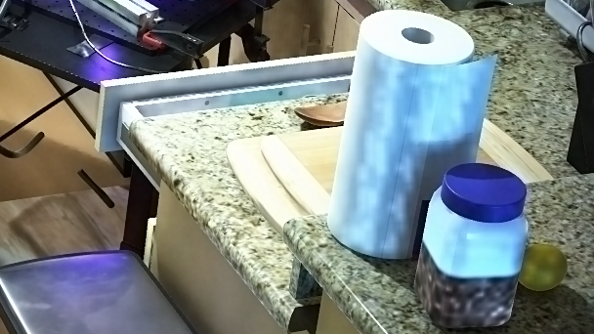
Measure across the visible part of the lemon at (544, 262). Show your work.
Real size ≈ 5.9 cm
Edges: (539, 290), (549, 244)
Apparent size = √((549 - 539)² + (290 - 244)²) = 47 px
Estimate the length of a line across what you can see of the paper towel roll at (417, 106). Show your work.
Real size ≈ 30.9 cm
Edges: (391, 258), (433, 14)
Apparent size = √((433 - 391)² + (258 - 14)²) = 248 px
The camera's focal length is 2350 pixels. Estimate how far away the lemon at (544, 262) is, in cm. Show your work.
Depth = focal length × real size / apparent size = 2350 × 5.9 / 47 = 295.0 cm
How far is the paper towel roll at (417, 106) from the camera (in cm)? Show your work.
Depth = focal length × real size / apparent size = 2350 × 30.9 / 248 = 292.8 cm
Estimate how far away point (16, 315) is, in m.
3.323
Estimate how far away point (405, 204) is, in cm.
290.4
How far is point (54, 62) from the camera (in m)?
3.782
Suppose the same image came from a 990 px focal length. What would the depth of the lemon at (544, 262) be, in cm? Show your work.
Depth = focal length × real size / apparent size = 990 × 5.9 / 47 = 124.3 cm
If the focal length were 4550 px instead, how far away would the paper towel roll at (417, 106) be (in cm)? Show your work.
Depth = focal length × real size / apparent size = 4550 × 30.9 / 248 = 566.9 cm
